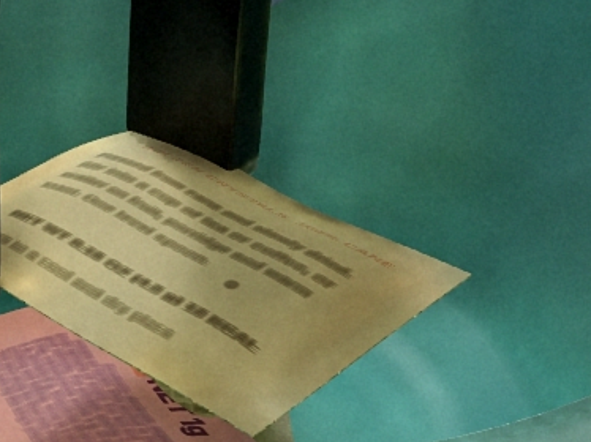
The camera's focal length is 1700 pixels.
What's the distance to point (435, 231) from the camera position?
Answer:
290 millimetres
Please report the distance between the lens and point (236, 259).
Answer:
221 millimetres
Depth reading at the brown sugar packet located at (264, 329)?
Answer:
209 millimetres
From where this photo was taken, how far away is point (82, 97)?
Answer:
303 millimetres
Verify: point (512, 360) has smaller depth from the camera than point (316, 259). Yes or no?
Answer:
no
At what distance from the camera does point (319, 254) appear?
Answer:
224 millimetres
